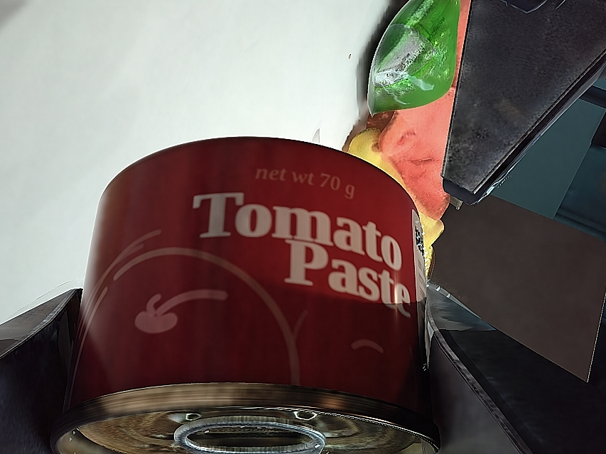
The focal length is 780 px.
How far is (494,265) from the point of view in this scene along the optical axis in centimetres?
104.3

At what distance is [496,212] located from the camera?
3.741ft

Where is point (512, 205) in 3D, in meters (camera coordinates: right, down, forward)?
(0.316, -0.033, 1.162)

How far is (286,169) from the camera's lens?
0.338ft

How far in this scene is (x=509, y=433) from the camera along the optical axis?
7.5 centimetres

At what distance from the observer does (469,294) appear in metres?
0.988

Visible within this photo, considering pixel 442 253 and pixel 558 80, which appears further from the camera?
pixel 442 253

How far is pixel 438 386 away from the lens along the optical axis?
3.97 inches

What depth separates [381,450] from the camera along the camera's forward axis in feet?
0.391

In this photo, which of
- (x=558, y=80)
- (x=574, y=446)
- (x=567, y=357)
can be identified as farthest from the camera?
(x=567, y=357)

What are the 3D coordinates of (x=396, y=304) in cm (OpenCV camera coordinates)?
(1.2, 1.0, 10.3)

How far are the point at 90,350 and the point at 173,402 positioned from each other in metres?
0.018

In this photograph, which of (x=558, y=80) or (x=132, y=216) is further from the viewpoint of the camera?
(x=558, y=80)

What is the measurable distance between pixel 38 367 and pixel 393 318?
0.155 feet

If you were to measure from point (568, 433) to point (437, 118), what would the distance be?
0.761 m

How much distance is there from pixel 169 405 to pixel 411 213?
47mm

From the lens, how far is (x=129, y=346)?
9.5 cm
